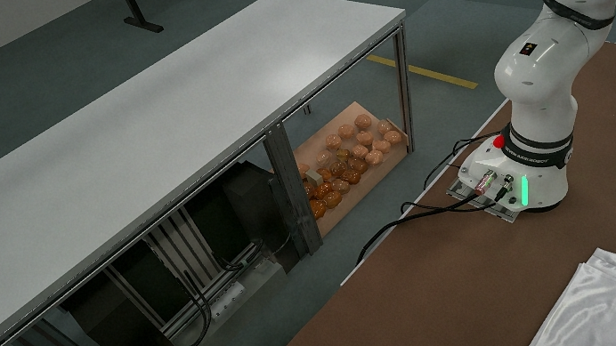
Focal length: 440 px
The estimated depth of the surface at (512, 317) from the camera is 2.6 ft.
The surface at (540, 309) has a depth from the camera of 2.6 ft.
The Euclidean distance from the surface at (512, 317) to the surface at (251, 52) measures 4.5 ft.
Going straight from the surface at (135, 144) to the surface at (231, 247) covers 1.8 ft.
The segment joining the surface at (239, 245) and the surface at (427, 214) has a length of 3.2 ft.
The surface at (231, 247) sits 5.8 ft from the camera.
